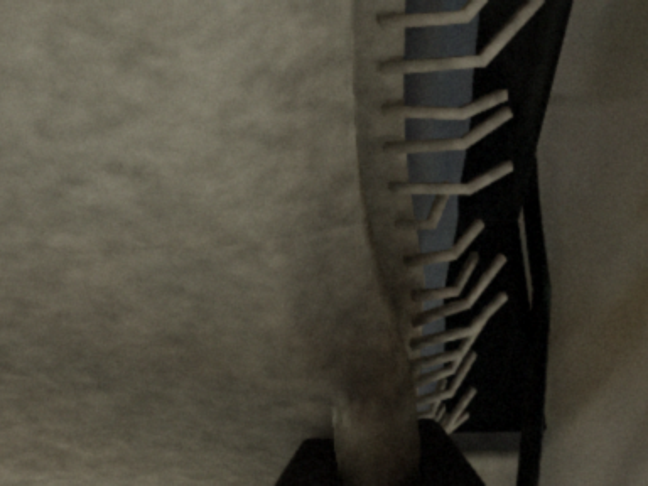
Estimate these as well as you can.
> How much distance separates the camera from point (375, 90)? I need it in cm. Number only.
8.1
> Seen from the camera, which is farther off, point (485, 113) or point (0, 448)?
point (485, 113)
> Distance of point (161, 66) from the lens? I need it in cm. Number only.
6.1
